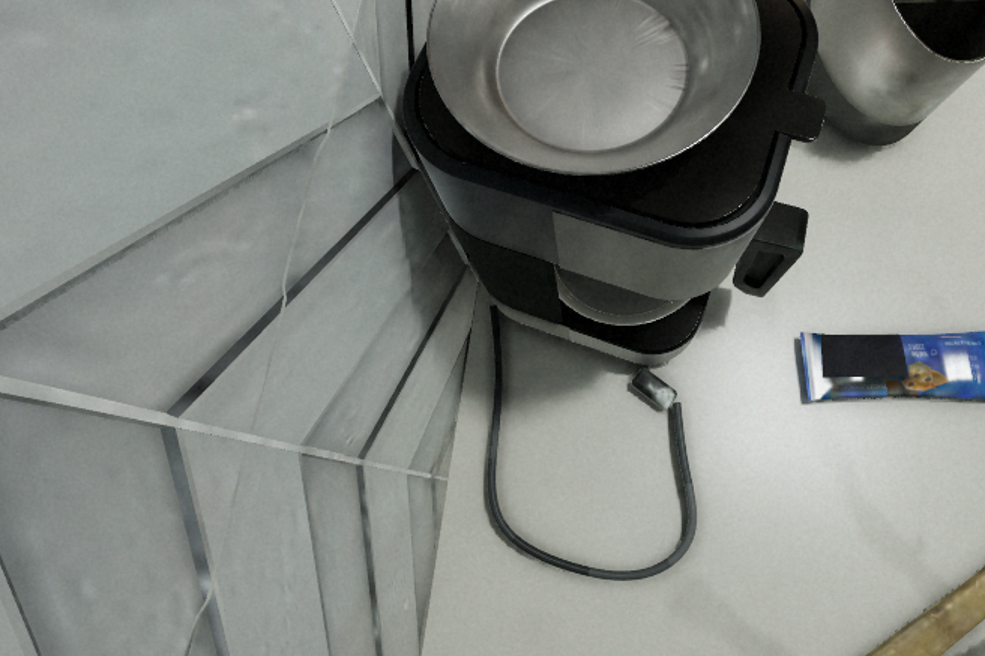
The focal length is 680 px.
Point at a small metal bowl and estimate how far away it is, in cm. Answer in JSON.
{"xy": [533, 21], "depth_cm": 31.0}
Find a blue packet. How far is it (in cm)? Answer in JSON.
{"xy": [882, 365], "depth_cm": 48.6}
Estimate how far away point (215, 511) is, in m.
0.19
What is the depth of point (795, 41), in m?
0.30
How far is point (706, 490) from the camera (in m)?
0.47
